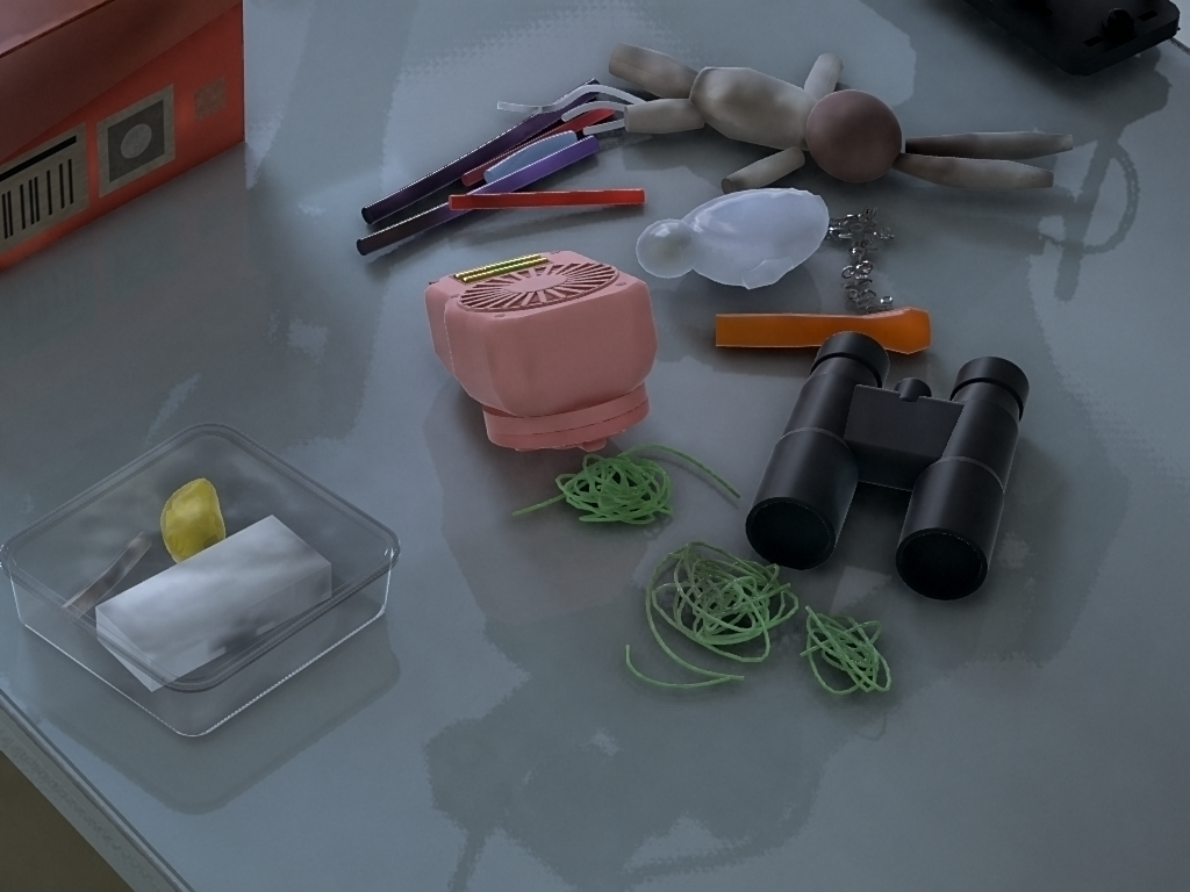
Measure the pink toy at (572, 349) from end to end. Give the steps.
Physical span ≈ 8.8 cm
Edge pixels: (450, 373), (656, 334)
Span in the image = √((656 - 450)² + (373 - 334)²) = 210 px
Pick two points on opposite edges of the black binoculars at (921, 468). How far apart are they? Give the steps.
Physical span ≈ 9.6 cm
Edge pixels: (780, 437), (1006, 487)
Span in the image = √((1006 - 780)² + (487 - 437)²) = 231 px
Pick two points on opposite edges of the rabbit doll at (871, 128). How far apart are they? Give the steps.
Physical span ≈ 20.6 cm
Edge pixels: (624, 115), (1072, 140)
Span in the image = √((1072 - 624)² + (140 - 115)²) = 449 px
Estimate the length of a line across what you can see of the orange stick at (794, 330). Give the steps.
Physical span ≈ 9.3 cm
Edge pixels: (715, 330), (930, 330)
Span in the image = 930 - 715 = 215 px
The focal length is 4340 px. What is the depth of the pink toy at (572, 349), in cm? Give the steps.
Distance = focal length × physical span / span in the image = 4340 × 8.8 / 210 = 181.9 cm
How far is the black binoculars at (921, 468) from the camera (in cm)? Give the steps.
Distance = focal length × physical span / span in the image = 4340 × 9.6 / 231 = 180.4 cm
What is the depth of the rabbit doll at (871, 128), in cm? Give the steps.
Distance = focal length × physical span / span in the image = 4340 × 20.6 / 449 = 199.1 cm
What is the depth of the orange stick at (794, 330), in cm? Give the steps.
Distance = focal length × physical span / span in the image = 4340 × 9.3 / 215 = 187.7 cm
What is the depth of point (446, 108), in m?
2.026
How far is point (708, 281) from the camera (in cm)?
193.3
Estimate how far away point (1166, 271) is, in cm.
195.0
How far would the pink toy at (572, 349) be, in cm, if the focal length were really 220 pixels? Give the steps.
Distance = focal length × physical span / span in the image = 220 × 8.8 / 210 = 9.2 cm
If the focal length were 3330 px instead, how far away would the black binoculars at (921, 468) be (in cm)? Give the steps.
Distance = focal length × physical span / span in the image = 3330 × 9.6 / 231 = 138.4 cm
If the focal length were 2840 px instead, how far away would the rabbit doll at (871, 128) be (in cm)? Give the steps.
Distance = focal length × physical span / span in the image = 2840 × 20.6 / 449 = 130.3 cm
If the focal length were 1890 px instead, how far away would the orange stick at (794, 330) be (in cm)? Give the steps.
Distance = focal length × physical span / span in the image = 1890 × 9.3 / 215 = 81.8 cm
